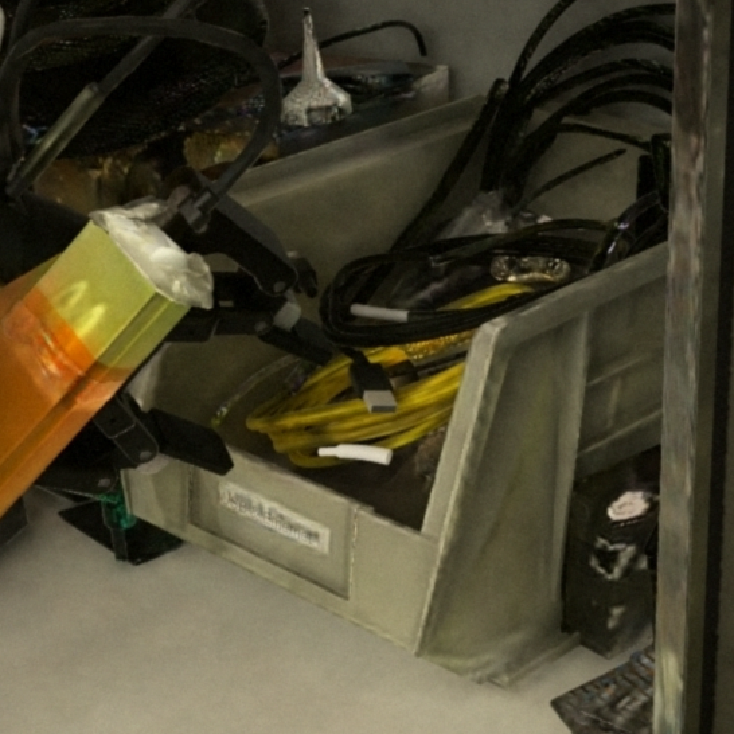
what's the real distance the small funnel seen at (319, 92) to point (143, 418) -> They're about 30.0 centimeters apart.
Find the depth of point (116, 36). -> Around 101.3 centimeters.
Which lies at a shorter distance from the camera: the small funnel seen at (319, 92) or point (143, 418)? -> Point (143, 418) is closest.
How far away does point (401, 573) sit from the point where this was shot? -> Maybe 80.9 centimeters.
